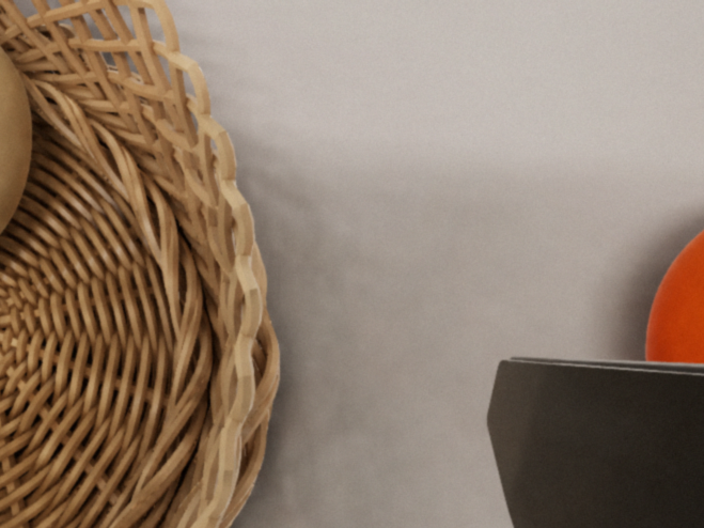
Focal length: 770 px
please estimate depth for point 119,106
(A) 40.5 centimeters
(B) 20.3 centimeters
(C) 161.8 centimeters
(D) 81.0 centimeters
-> B
For alignment with point 119,106, what lateral step should the arm take?
(A) 3.6 centimeters to the left
(B) 3.6 centimeters to the right
-> A
Would moving the gripper 12 centimeters in its pointing direction leave it still before point 535,346?
(A) No
(B) Yes
-> A
How far left or right of the fingertips is point 535,346?
(A) 7.3 centimeters to the right
(B) 7.3 centimeters to the left
-> A
